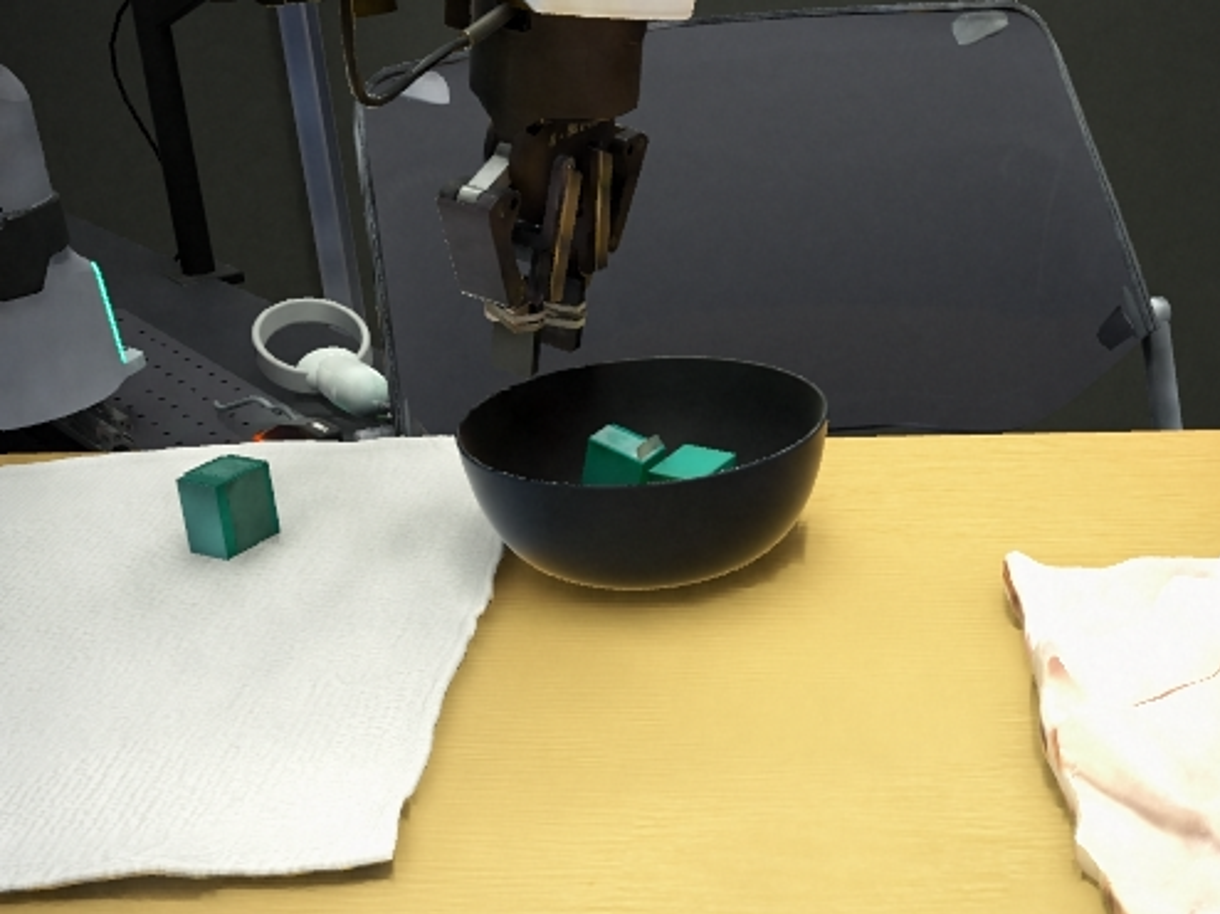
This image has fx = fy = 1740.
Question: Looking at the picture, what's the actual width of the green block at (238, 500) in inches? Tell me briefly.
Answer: The physical width of the green block at (238, 500) comes out to 1.7 inches.

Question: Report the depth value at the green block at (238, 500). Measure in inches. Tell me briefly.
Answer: Seen from the camera, the green block at (238, 500) lies at a depth of 32.5 inches.

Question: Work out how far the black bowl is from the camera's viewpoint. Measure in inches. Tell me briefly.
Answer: In camera coordinates, the black bowl has a depth of 29.0 inches.

